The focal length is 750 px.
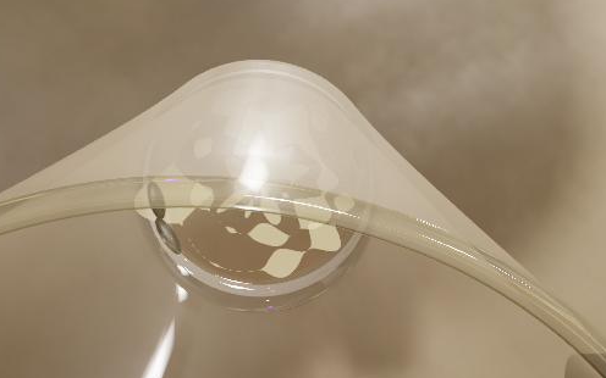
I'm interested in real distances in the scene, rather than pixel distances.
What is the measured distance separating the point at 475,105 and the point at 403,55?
3.1 centimetres

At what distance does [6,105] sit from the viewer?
0.260m

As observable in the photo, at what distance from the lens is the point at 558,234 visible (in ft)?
0.906

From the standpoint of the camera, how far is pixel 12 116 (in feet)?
0.856

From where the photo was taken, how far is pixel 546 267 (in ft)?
0.915

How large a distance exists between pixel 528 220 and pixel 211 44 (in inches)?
5.12

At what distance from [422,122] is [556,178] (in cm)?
5.3

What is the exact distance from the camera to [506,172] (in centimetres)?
27.0

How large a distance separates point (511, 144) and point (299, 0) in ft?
0.296

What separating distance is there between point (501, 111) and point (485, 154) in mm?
16

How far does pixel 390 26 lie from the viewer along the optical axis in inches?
10.16

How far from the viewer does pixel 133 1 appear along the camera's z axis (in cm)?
25.4

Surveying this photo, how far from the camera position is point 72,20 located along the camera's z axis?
254 mm

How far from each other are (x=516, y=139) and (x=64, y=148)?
0.161 meters

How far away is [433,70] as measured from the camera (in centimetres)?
26.2

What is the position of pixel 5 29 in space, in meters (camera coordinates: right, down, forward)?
(-0.102, -0.055, 0.255)

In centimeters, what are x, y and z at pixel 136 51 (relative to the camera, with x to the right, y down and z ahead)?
(-5.8, -4.7, 25.7)

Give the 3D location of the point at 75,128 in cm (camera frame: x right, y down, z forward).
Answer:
(-8.1, -2.1, 26.3)
